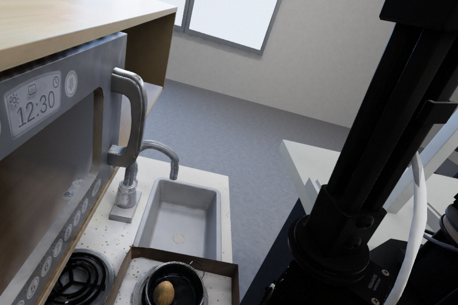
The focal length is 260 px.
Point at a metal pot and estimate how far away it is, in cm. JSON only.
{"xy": [186, 275], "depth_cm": 46.3}
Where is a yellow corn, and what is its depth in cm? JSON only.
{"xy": [162, 293], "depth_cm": 40.3}
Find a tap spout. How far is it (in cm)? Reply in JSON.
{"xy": [150, 143], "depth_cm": 50.5}
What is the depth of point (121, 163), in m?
0.285
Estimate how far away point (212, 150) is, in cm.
213.1
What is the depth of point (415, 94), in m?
0.090
